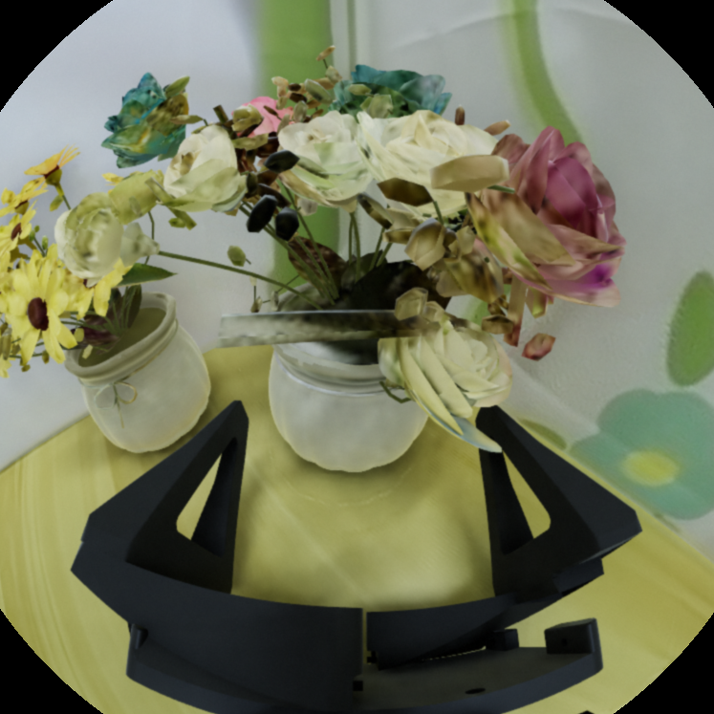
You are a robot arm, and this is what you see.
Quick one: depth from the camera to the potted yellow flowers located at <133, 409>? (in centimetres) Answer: About 13.2 cm
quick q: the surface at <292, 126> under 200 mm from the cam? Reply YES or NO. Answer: YES
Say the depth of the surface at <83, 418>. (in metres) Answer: About 0.172 m
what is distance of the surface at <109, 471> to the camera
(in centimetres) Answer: About 14.2 cm
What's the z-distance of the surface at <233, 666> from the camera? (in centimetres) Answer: About 3.0 cm
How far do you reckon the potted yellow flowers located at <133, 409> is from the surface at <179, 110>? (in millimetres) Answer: About 146 mm
